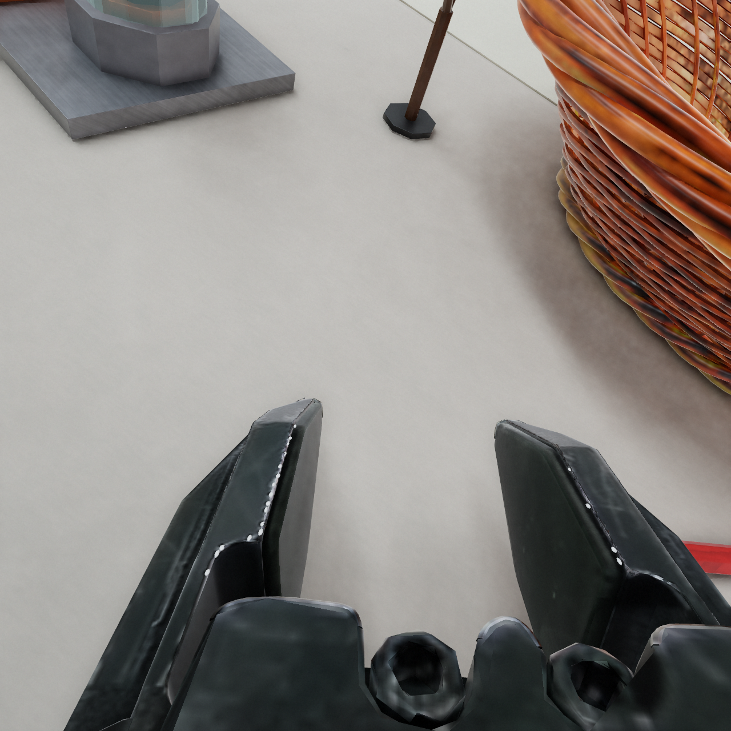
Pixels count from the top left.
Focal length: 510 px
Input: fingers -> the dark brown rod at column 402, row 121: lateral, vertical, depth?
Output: Left: 0.2 cm, then up: 5.8 cm, then forward: 16.9 cm.
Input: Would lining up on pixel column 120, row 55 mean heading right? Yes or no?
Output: No.
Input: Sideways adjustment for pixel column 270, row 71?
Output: Left: 6.0 cm.
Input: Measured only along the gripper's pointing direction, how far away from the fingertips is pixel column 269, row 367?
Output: About 3.8 cm.
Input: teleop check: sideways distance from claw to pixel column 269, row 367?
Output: Left: 3.9 cm.
